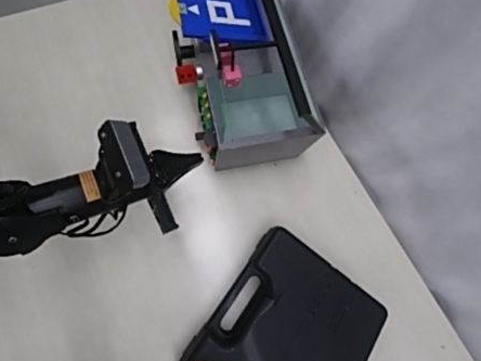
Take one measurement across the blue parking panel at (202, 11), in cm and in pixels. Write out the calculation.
Physical size ≈ 15.1 cm
Edge pixels: (170, 9), (257, 16)
Apparent size = sqrt((257 - 170)^2 + (16 - 9)^2) = 87 px
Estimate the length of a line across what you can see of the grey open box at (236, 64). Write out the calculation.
Physical size ≈ 18.2 cm
Edge pixels: (197, 78), (295, 44)
Apparent size = sqrt((295 - 197)^2 + (78 - 44)^2) = 104 px
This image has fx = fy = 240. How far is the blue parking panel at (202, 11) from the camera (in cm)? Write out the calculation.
Distance = focal length * physical size / apparent size = 240 * 15.1 / 87 = 41.7 cm
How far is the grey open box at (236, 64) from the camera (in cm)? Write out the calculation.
Distance = focal length * physical size / apparent size = 240 * 18.2 / 104 = 42.0 cm
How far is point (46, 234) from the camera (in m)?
0.265
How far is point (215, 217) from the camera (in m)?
0.450
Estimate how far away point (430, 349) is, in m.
0.414
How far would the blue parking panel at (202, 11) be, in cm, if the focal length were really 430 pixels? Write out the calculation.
Distance = focal length * physical size / apparent size = 430 * 15.1 / 87 = 74.6 cm
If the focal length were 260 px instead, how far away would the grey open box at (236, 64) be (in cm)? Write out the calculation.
Distance = focal length * physical size / apparent size = 260 * 18.2 / 104 = 45.5 cm
